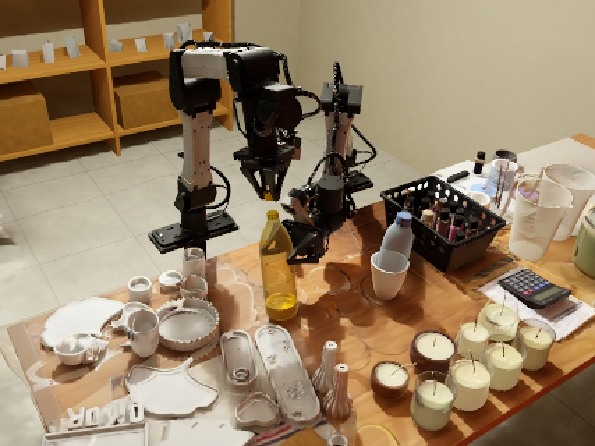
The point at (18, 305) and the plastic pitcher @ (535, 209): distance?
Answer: 1.99 metres
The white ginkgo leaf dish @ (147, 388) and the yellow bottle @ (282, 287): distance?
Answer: 0.32 metres
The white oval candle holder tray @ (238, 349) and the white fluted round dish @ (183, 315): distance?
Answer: 0.15 metres
